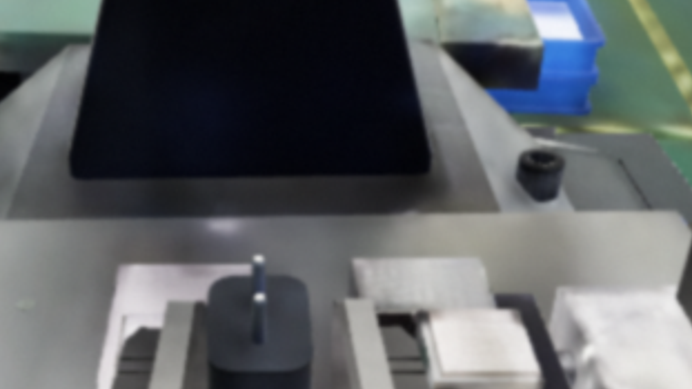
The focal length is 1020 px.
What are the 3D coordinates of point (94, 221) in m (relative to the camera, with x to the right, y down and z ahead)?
(-0.103, 0.011, 0.410)

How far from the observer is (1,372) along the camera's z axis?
0.325m

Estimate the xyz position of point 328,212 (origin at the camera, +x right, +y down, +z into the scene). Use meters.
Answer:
(-0.008, 0.008, 0.431)

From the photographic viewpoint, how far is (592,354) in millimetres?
250

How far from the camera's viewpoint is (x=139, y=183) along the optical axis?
44.7cm

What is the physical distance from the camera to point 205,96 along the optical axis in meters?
0.443

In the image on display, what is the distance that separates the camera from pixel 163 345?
16.6 centimetres

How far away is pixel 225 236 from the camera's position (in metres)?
0.405

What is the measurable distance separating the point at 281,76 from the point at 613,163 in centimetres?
28.0

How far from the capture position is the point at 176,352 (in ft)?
0.540

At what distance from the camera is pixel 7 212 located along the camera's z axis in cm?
42.2

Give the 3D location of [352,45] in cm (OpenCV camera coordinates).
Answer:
(0.2, -6.3, 44.3)

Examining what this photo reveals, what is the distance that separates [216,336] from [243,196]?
21.8 cm

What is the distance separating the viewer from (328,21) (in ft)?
1.443
